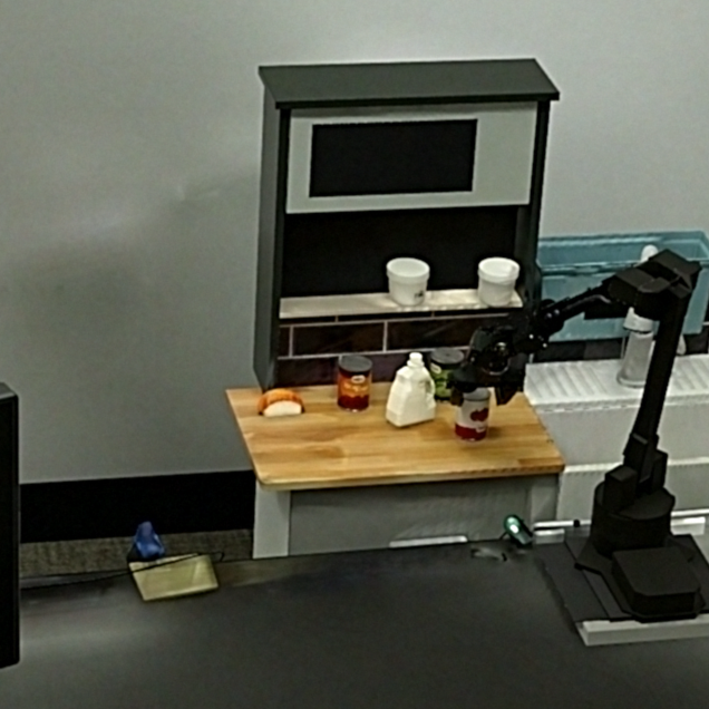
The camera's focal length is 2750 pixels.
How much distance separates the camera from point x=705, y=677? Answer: 313 cm
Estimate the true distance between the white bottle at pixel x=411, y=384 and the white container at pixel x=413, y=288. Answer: 13 cm
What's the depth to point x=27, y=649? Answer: 311 cm
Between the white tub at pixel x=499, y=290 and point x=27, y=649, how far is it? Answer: 83 cm
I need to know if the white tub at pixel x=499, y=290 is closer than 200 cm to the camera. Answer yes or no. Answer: No
